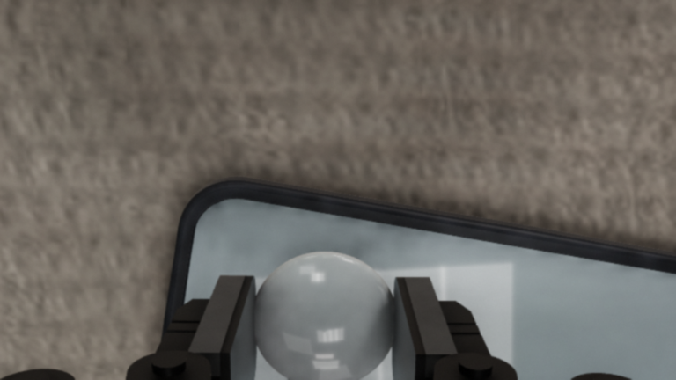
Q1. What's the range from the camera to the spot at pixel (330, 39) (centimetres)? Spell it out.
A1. seventeen centimetres

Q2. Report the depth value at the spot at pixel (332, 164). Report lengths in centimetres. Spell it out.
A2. eighteen centimetres

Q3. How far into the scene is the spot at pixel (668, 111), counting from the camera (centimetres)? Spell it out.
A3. eighteen centimetres

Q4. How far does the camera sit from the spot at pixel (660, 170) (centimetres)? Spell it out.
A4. eighteen centimetres

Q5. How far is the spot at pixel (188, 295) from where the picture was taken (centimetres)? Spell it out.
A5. nineteen centimetres

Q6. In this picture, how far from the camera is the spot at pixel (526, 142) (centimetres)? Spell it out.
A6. eighteen centimetres

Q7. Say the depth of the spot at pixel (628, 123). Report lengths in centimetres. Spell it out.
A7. eighteen centimetres

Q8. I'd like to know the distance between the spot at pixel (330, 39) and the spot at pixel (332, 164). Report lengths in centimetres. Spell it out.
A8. three centimetres

